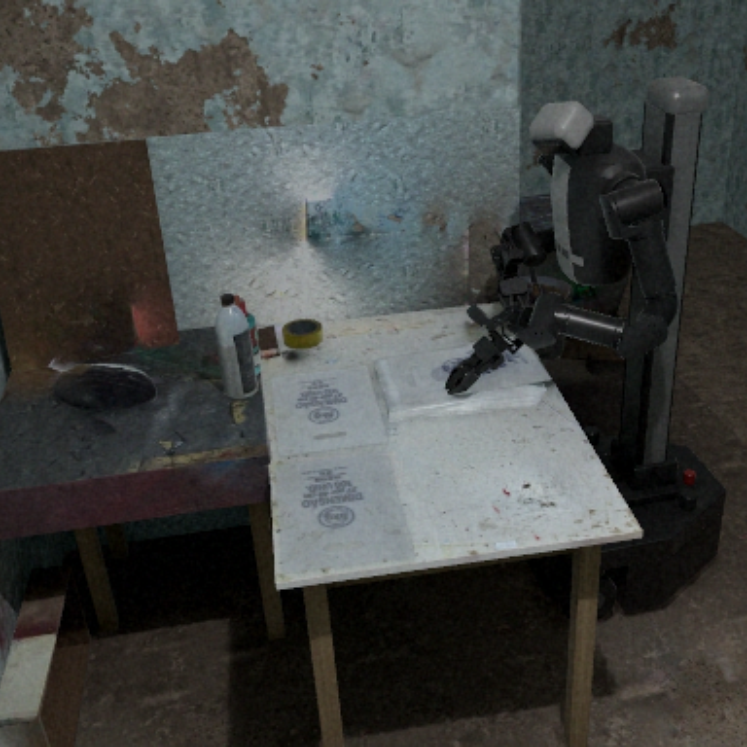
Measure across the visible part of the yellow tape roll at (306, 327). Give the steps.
Physical size ≈ 11.8 cm
Opposite edges: (282, 334), (322, 334)
Apparent size = 322 - 282 = 40 px
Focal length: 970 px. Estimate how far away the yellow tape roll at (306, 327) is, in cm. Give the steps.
Depth = focal length · physical size / apparent size = 970 · 11.8 / 40 = 286.1 cm
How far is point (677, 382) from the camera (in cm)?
412.2
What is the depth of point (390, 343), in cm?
289.1
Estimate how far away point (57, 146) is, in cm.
263.1
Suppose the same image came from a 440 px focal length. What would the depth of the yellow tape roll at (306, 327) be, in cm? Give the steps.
Depth = focal length · physical size / apparent size = 440 · 11.8 / 40 = 129.8 cm
